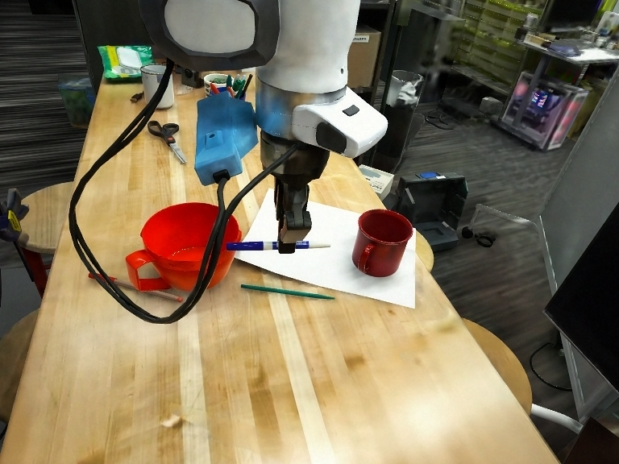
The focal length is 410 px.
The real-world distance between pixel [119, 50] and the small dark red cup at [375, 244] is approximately 108.8 centimetres.
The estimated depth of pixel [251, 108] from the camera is 42.4 centimetres.
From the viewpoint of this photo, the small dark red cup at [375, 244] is 63.6 centimetres away.
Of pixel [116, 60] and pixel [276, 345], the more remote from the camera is pixel [116, 60].
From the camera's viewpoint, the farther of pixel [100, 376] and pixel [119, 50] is pixel [119, 50].
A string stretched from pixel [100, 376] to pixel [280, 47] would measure 42.9 centimetres.
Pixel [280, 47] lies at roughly 33.9 centimetres from the camera.
